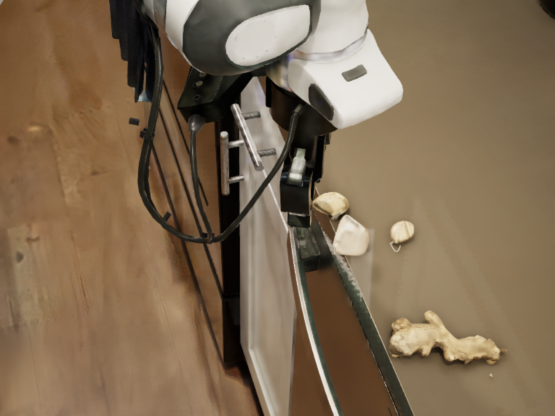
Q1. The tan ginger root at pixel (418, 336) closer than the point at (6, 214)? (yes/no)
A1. Yes

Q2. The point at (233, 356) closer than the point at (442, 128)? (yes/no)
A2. No

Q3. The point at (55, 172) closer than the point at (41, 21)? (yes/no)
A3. Yes

